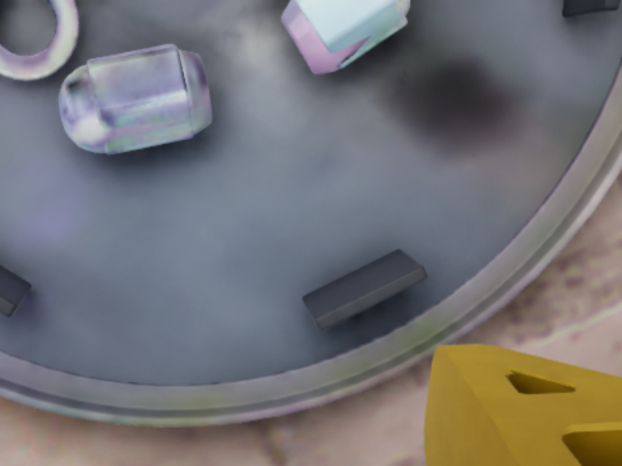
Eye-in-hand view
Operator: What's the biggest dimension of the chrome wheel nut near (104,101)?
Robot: 3.0 cm
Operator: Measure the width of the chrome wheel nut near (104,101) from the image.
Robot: 1.9 cm
